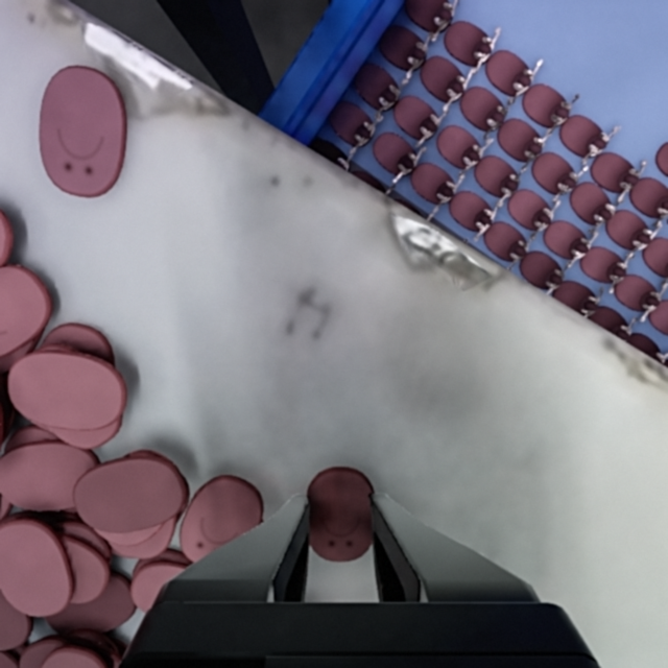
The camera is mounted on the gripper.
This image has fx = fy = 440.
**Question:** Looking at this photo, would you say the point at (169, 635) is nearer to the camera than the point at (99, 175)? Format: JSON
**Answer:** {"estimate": true}

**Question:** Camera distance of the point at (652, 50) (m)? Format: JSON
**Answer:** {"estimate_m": 0.316}

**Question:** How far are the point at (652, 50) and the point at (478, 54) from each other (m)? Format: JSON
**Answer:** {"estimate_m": 0.129}

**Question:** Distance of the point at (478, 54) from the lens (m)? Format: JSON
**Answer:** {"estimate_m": 0.309}

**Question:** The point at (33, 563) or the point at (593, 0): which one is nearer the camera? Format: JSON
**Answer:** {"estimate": "point at (33, 563)"}

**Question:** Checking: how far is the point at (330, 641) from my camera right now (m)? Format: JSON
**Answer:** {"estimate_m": 0.062}

